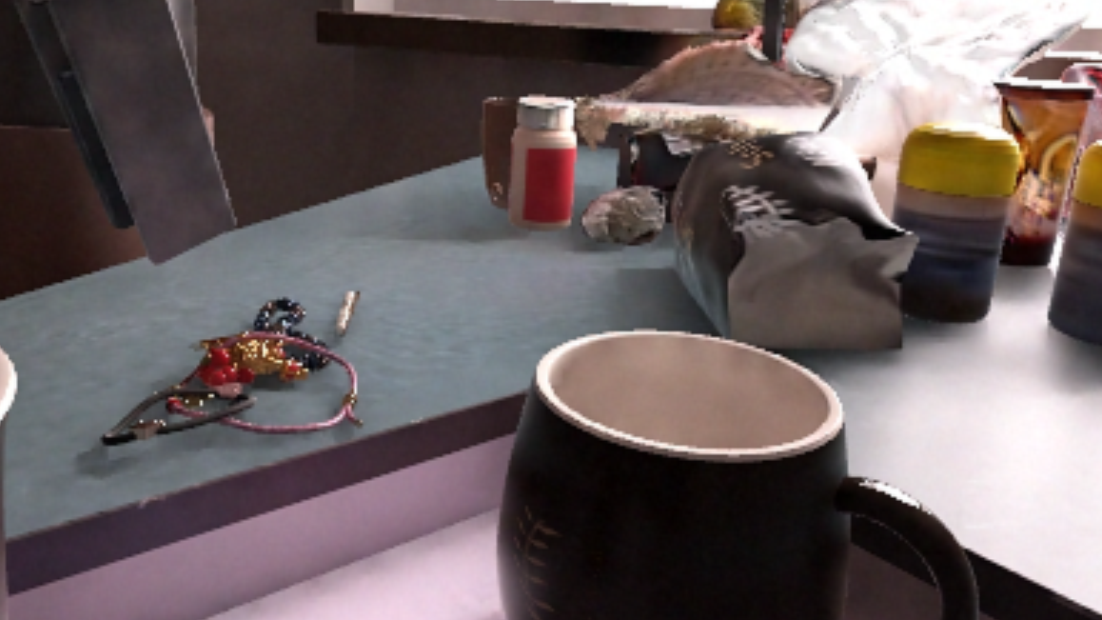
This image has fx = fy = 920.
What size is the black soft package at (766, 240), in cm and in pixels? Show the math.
Physical size ≈ 13.8 cm
Opposite edges: (674, 240), (919, 240)
Size in the image = 919 - 674 = 245 px
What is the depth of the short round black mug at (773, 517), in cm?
19.8
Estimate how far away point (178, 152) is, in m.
0.22
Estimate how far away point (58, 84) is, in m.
0.22
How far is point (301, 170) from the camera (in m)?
1.39
